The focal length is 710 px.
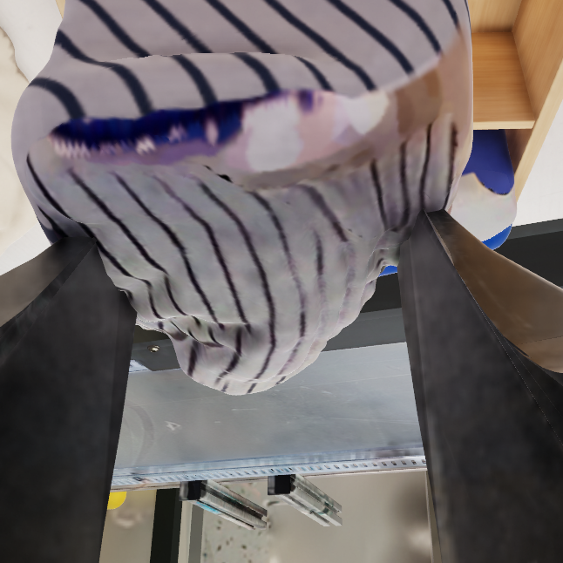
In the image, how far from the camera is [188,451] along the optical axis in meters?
0.836

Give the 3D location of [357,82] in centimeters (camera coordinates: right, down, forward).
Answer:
(1.2, -3.0, 10.8)

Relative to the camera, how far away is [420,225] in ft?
0.415

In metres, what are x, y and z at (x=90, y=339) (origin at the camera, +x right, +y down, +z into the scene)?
(-0.031, 0.009, 0.117)

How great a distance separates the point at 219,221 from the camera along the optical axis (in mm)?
117

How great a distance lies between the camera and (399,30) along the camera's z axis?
11.3cm

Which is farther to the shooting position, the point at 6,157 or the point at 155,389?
the point at 155,389

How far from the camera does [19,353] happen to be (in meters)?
0.088

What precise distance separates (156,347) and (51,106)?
46.2cm

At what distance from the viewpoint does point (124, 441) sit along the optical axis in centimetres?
80.3

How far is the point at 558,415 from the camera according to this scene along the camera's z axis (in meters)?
0.066

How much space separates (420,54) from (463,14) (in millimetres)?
15

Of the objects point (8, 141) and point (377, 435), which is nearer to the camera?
point (8, 141)

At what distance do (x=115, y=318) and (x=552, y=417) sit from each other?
0.088 metres

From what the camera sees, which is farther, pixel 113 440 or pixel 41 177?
pixel 113 440

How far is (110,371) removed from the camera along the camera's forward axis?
0.429 ft
